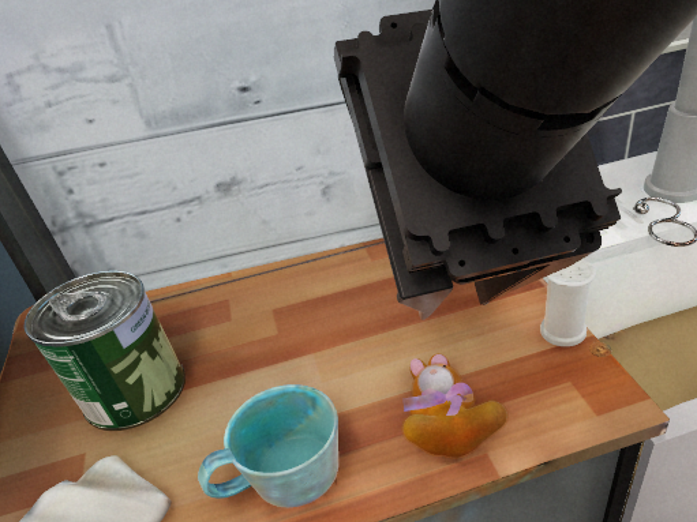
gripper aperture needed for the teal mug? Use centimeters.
5.9
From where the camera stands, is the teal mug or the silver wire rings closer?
teal mug
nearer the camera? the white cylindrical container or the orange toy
orange toy
